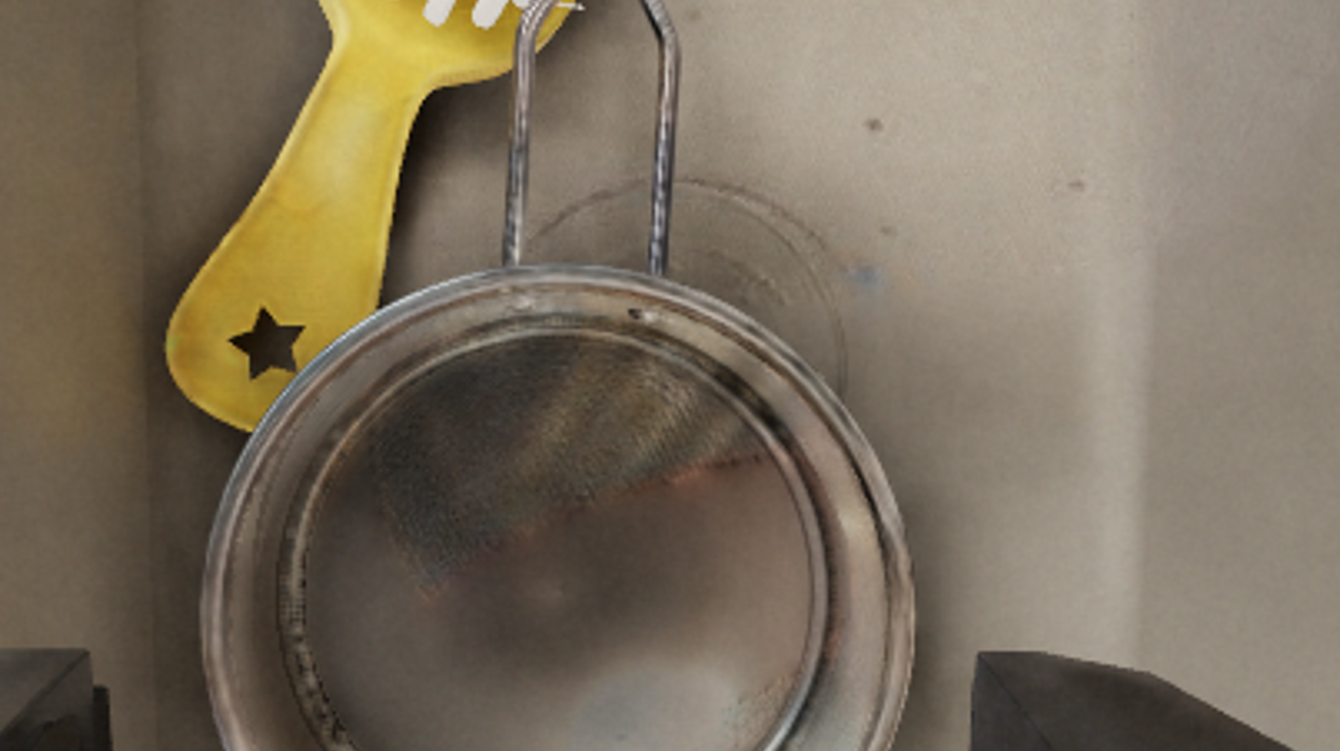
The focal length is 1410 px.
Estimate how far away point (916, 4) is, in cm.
22.2
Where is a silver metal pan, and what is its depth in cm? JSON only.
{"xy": [670, 646], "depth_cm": 22.5}
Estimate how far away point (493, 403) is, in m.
0.221
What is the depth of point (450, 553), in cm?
22.3
